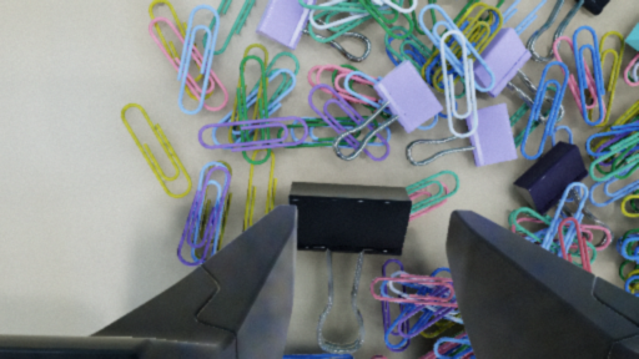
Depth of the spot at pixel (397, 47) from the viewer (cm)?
~13.9 cm
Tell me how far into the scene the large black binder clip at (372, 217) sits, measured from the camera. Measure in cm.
~12.8 cm
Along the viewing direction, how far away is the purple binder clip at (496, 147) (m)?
~0.138 m
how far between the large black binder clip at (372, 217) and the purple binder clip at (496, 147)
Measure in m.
~0.042 m
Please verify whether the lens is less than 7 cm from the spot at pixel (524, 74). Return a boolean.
false
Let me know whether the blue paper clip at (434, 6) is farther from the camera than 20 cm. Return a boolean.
false
